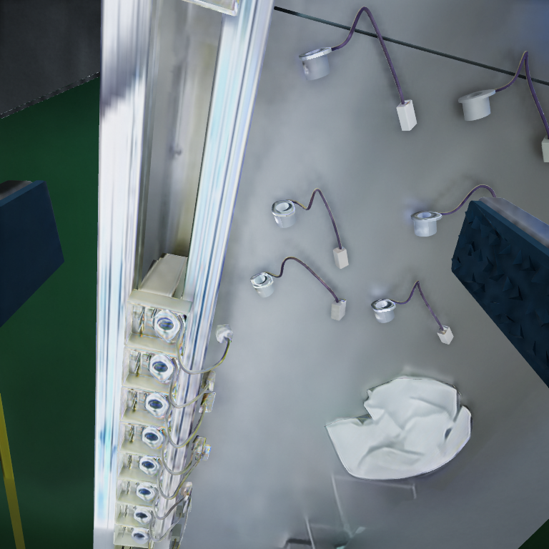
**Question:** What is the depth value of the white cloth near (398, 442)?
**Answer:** It's roughly 0.604 metres from the lens.

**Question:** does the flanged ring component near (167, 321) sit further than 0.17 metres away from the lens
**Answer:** Yes

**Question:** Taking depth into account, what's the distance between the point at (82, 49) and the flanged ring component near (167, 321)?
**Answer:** Around 0.697 metres.

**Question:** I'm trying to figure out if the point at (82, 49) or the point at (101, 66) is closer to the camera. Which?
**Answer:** It's the point at (101, 66).

